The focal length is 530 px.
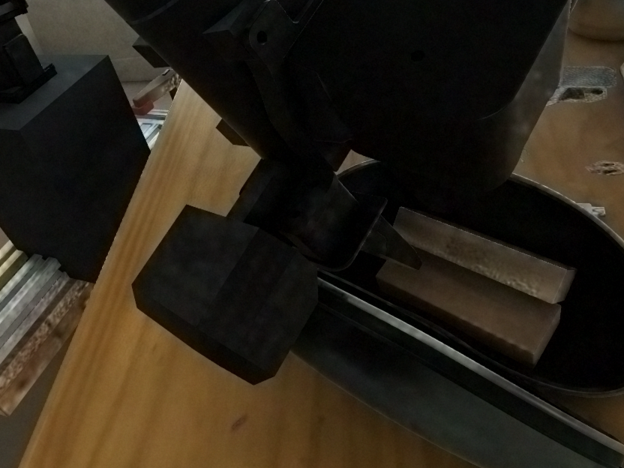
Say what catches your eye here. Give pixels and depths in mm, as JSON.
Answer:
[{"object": "rectangular block", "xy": [493, 251], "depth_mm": 227}]

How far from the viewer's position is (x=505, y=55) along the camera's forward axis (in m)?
0.116

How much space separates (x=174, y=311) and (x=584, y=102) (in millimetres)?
314

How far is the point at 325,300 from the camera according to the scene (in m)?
0.185

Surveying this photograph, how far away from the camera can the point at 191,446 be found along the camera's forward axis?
22.7 cm

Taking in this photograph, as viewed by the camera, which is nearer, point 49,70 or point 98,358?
point 98,358

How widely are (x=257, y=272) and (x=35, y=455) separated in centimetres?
16.3

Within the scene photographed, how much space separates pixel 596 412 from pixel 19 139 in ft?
1.586

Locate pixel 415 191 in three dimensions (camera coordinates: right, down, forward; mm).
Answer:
(46, -19, 246)

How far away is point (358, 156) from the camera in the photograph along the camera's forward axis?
35.3cm

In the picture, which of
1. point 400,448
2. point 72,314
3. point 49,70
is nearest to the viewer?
point 400,448

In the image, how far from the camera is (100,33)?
1.831m

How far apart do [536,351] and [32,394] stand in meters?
1.475

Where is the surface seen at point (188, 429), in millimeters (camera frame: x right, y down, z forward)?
(-54, 86, 233)

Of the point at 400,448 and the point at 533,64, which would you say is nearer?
the point at 533,64

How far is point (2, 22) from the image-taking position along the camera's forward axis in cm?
47.9

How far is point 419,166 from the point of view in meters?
0.138

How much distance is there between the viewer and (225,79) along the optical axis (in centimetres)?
14.8
